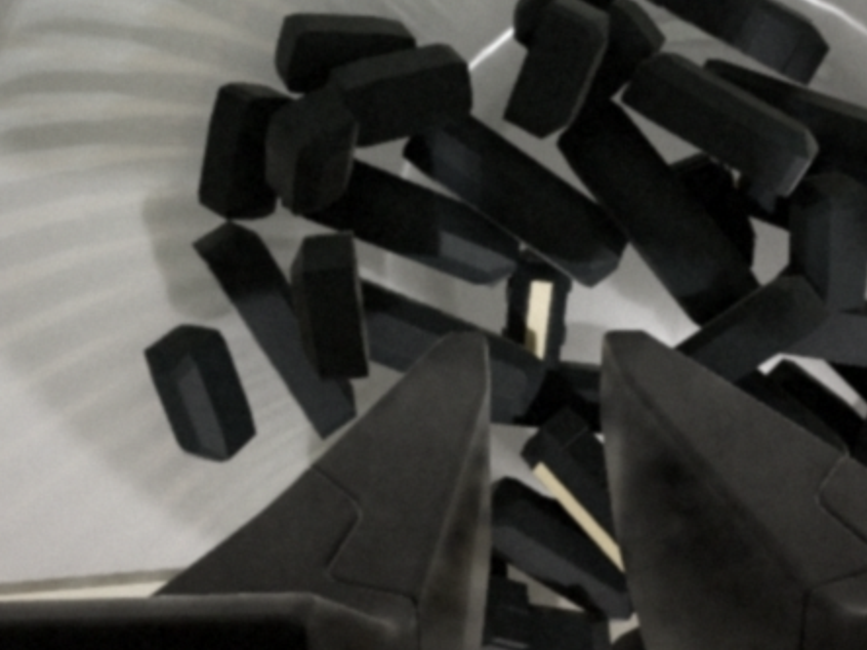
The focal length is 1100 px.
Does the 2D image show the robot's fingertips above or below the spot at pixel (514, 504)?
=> above
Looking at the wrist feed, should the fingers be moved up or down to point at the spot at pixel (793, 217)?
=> up
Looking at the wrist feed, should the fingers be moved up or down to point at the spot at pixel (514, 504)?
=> down
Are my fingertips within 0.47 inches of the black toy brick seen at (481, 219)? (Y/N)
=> N
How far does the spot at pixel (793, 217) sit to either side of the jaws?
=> right: 1 inch
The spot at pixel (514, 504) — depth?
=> 5 inches
